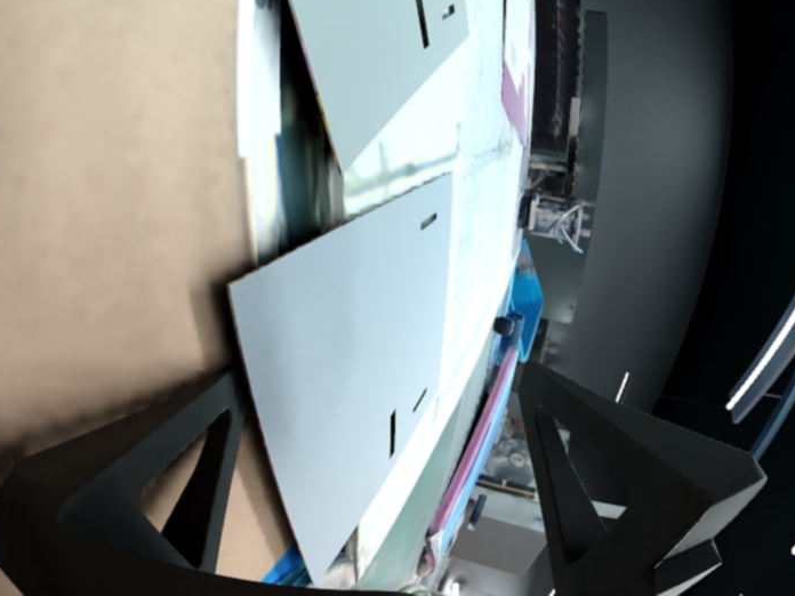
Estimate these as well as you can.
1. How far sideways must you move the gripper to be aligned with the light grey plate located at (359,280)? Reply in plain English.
Looks like 0.009 metres to the left.
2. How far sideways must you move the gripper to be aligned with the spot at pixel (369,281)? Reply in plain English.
Looks like 0.005 metres to the left.
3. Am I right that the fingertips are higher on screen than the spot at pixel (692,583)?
Yes.
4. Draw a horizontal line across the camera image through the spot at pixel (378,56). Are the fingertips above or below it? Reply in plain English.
The fingertips appear below the spot at pixel (378,56) in the camera image.
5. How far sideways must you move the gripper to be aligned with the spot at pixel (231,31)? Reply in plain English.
Looks like 0.042 metres to the left.
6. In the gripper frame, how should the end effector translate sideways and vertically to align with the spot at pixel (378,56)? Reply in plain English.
Move the gripper 0.002 metres to the left and 0.097 metres up.
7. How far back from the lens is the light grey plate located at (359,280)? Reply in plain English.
Estimated at 0.157 metres.
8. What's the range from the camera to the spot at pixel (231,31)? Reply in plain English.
Roughly 0.086 metres.
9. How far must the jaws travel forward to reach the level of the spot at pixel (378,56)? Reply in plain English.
The spot at pixel (378,56): 0.074 metres.
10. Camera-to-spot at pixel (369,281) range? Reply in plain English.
Around 0.166 metres.
